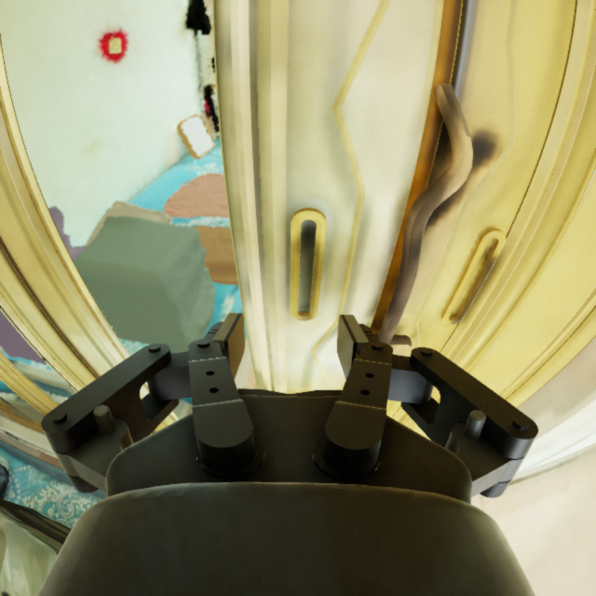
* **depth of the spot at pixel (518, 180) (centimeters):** 12
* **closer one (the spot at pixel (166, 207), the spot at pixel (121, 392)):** spot at pixel (121, 392)
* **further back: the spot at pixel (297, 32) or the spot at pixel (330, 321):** spot at pixel (330, 321)
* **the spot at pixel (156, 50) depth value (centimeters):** 8
